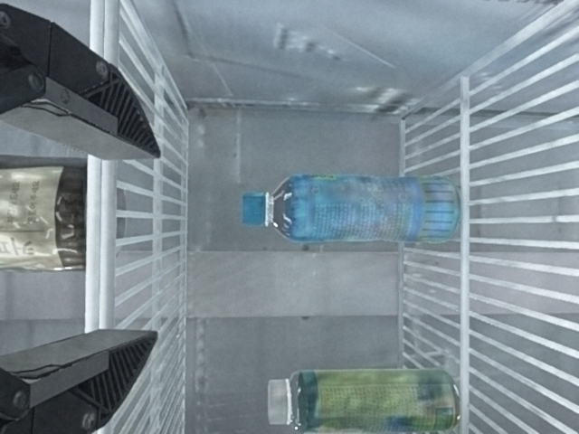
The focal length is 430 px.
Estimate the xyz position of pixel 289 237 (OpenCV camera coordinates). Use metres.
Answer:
(0.000, 0.019, 0.404)

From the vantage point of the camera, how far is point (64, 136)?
0.480 feet

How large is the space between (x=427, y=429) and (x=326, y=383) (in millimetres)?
105

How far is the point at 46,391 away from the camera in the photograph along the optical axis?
0.113 meters

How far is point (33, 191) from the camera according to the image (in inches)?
8.59

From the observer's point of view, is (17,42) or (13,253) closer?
(17,42)

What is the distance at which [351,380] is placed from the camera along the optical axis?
0.405 meters

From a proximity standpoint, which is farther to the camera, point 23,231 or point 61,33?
point 23,231

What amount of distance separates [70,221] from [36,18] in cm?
12.8

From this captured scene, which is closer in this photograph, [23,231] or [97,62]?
[97,62]

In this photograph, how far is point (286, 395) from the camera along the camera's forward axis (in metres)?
0.396

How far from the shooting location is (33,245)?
0.220 metres

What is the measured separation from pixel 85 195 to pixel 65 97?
0.363ft

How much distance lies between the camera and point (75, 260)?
22.8cm

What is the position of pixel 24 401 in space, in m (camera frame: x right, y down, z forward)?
(-0.065, 0.045, 0.105)

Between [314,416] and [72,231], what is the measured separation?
0.274 metres

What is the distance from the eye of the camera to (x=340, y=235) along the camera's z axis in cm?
40.1
